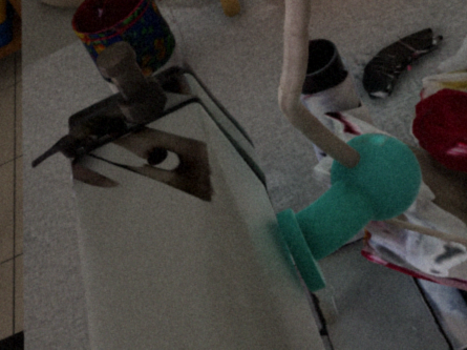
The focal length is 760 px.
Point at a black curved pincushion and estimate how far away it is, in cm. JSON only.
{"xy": [398, 54], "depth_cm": 61.0}
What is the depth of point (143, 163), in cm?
30.9
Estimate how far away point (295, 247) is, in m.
0.307
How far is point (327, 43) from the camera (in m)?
0.458
